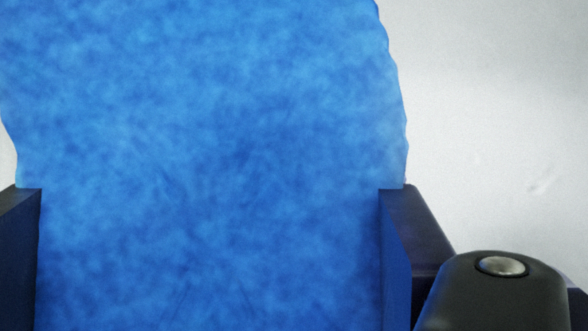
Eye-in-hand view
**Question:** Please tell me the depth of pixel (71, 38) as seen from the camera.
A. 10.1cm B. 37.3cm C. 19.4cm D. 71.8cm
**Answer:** A. 10.1cm

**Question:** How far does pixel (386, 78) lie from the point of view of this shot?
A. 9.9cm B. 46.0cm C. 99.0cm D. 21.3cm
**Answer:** A. 9.9cm

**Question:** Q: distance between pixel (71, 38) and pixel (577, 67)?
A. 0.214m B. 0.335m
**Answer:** A. 0.214m

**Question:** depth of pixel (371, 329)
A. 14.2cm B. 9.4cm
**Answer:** B. 9.4cm

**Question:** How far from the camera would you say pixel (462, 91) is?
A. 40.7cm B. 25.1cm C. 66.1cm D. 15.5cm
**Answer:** B. 25.1cm

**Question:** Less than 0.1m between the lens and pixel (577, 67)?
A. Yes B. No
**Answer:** B. No

